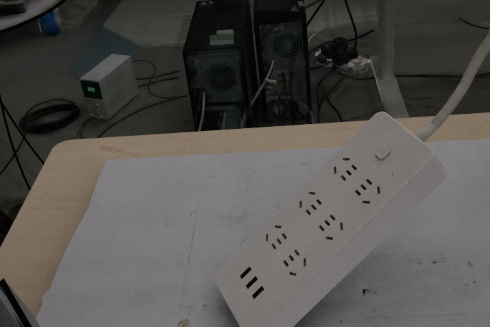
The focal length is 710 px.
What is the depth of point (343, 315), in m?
0.624
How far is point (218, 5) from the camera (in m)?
2.187
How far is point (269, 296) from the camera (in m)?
0.588
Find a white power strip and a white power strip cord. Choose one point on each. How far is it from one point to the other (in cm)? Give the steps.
White power strip: at (326, 225), depth ≈ 59.0 cm
White power strip cord: at (446, 108), depth ≈ 59.5 cm
Gap across the image ≈ 13.9 cm
Depth gap = 59.5 - 59.0 = 0.5 cm
Total distance = √(gap across the image² + depth gap²) = √(13.9² + 0.5²) = 13.9 cm
